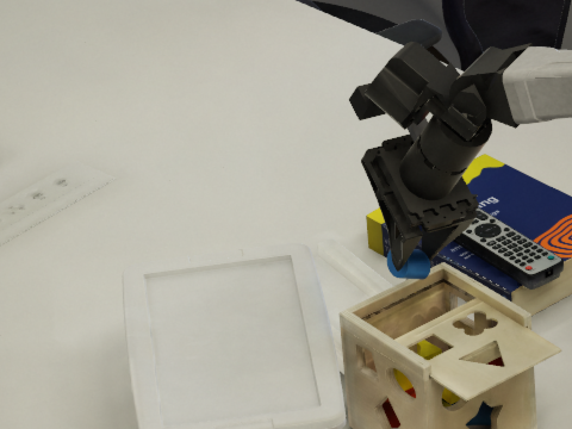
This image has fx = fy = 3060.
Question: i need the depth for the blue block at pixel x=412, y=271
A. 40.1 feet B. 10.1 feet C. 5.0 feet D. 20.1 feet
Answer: B

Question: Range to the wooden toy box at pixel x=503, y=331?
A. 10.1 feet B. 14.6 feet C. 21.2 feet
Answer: A

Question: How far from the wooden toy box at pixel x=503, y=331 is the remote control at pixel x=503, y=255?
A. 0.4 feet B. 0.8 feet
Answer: B

